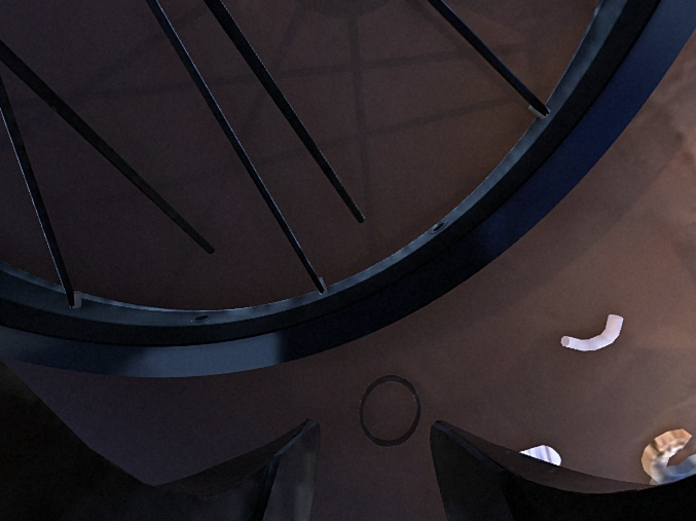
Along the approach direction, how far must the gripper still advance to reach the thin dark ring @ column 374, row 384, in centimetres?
0.7
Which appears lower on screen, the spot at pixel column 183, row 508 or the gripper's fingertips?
The spot at pixel column 183, row 508.
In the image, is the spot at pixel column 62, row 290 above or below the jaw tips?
Above.
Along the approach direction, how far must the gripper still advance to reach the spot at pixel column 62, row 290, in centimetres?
1.0
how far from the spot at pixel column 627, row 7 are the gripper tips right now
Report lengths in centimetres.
14.1
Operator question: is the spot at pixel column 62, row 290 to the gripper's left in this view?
Yep.
